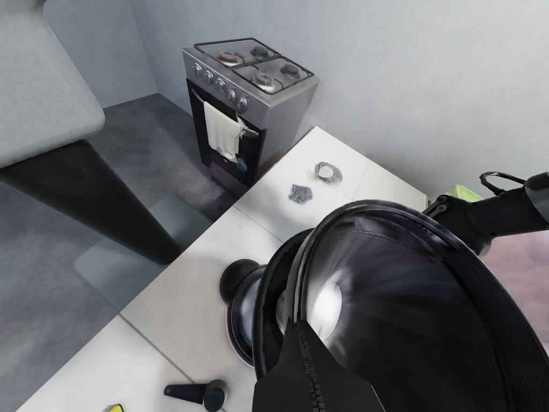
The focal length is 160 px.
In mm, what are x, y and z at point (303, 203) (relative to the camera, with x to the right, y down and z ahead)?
(94, -9, 514)

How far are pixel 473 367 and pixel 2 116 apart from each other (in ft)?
1.57

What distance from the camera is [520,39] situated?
0.57 meters

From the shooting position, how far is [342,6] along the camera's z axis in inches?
28.95

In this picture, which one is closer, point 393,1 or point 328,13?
point 393,1

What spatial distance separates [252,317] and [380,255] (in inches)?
4.34

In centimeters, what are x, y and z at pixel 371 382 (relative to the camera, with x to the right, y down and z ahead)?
(6.3, 11.4, 10.4)

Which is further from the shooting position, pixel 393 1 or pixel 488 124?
pixel 488 124

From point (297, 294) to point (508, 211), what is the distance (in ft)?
0.94

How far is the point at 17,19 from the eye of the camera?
160mm

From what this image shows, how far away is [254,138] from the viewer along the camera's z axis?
0.80 m

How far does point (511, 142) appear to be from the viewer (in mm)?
730

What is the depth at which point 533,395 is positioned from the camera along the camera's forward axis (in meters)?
0.08

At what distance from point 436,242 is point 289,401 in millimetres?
136

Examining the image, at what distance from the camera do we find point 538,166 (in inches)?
28.77

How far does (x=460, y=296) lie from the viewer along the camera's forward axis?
10.6 centimetres

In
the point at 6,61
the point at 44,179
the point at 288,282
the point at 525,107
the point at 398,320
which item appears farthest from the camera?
the point at 525,107

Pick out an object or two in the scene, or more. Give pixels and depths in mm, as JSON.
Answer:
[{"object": "black utensil", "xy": [186, 391], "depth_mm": 264}, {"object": "steel wool scourer", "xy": [302, 193], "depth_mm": 518}, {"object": "gas stove", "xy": [281, 100], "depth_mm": 709}]
